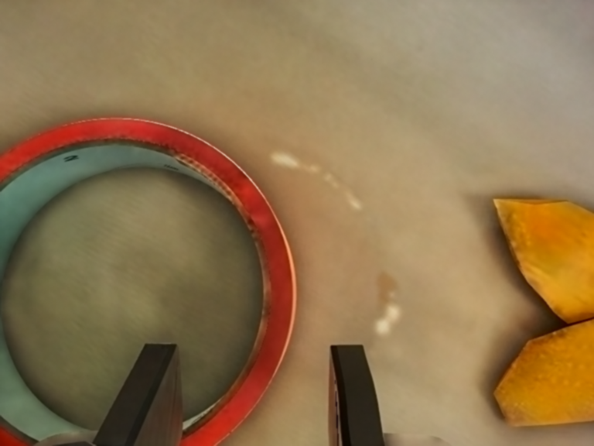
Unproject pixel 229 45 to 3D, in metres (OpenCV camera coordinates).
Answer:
(-0.021, -0.054, 0.201)

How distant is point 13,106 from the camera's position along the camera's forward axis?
0.652ft

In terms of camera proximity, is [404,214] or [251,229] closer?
[251,229]

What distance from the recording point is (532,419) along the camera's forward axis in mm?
182

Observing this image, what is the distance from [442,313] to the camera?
190 millimetres

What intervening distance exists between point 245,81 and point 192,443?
0.104 metres

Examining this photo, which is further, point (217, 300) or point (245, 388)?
point (217, 300)

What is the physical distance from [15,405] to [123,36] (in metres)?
0.111

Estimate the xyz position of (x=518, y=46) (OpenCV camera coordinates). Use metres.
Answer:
(0.068, -0.054, 0.201)

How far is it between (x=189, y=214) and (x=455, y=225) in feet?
0.257

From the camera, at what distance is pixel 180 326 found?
19.0cm

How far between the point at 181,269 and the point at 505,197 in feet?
0.320

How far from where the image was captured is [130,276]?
0.629 ft

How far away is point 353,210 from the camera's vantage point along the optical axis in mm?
194

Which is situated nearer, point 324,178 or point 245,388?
point 245,388

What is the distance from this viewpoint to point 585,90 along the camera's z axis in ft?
0.653

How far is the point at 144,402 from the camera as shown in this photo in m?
0.110

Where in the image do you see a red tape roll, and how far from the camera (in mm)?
(154, 142), 171 mm
